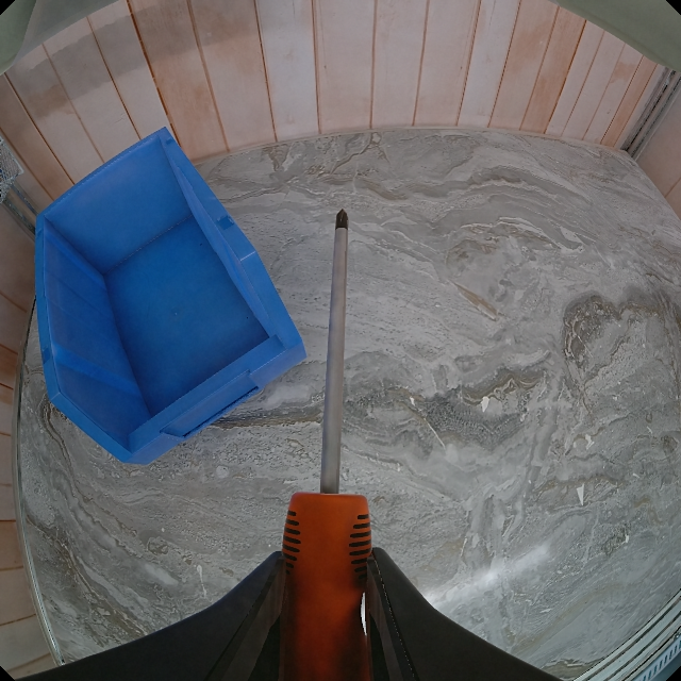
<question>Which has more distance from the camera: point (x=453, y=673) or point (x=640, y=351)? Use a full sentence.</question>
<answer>In terms of distance to the camera, between point (x=640, y=351) and point (x=453, y=673) the larger belongs to point (x=640, y=351).</answer>
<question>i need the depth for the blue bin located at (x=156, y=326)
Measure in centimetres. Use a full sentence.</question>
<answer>The blue bin located at (x=156, y=326) has a depth from the camera of 26.7cm.</answer>
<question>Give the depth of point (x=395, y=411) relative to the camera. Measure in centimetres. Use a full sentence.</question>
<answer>The camera is separated from point (x=395, y=411) by 24.3cm.</answer>
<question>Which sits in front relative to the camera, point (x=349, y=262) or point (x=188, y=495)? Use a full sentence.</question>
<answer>Of point (x=349, y=262) and point (x=188, y=495), nearest the camera position is point (x=188, y=495).</answer>
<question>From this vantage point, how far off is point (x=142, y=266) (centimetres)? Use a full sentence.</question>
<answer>From the viewpoint of this photo, point (x=142, y=266) is 29.3cm away.</answer>
